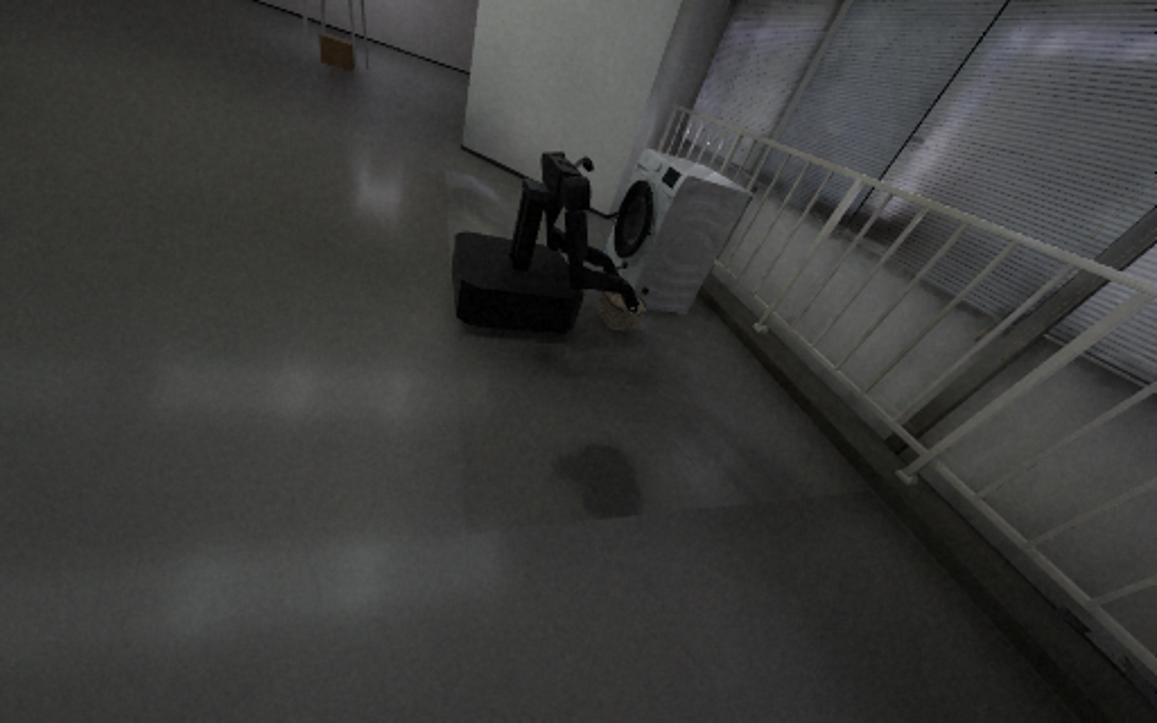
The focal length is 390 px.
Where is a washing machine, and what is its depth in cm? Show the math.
Position in the image: (663, 254)
Opposite edges: (621, 204), (716, 259)
Size in pixels = sqrt((716 - 621)^2 + (259 - 204)^2) = 110 px
Actual size ≈ 72.6 cm
Depth = focal length * actual size / size in pixels = 390 * 72.6 / 110 = 257.4 cm
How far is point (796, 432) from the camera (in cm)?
203.9
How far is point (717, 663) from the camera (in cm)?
105.8
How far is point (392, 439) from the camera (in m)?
1.288
